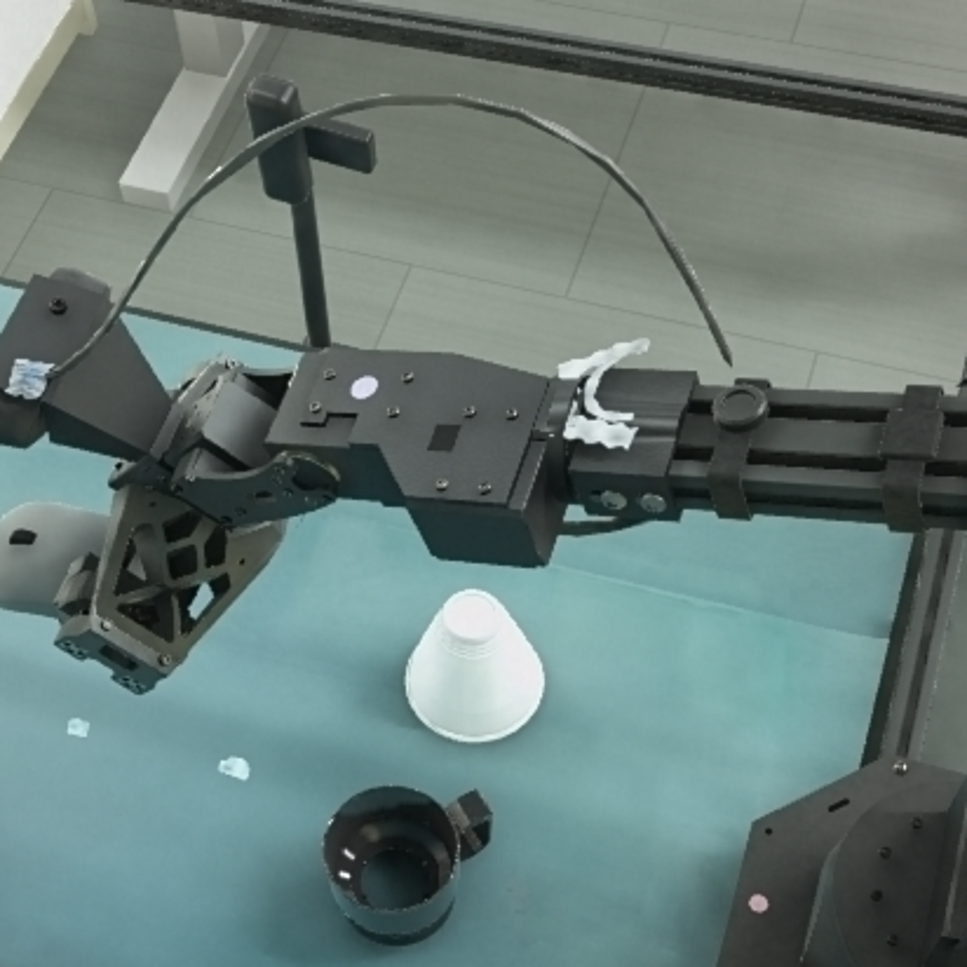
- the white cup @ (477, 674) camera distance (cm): 98
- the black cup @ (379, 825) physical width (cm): 8
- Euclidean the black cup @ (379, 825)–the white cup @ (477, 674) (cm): 10
